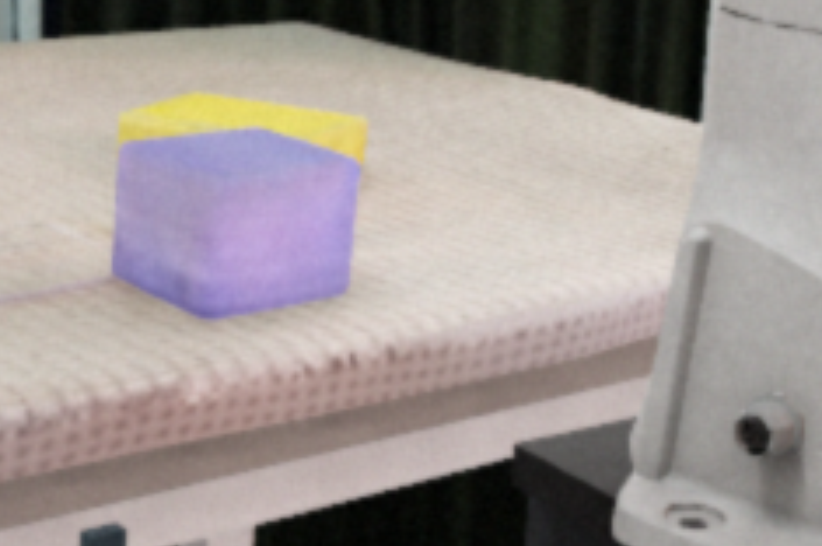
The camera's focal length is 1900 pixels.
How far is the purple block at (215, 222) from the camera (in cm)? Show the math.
True size ≈ 9.2 cm
Opposite edges: (115, 222), (352, 222)
Size in the image = 352 − 115 = 237 px
Depth = focal length × true size ÷ size in the image = 1900 × 9.2 ÷ 237 = 73.8 cm
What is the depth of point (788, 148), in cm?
50.6
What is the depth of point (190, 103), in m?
0.938
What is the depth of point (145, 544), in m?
0.733
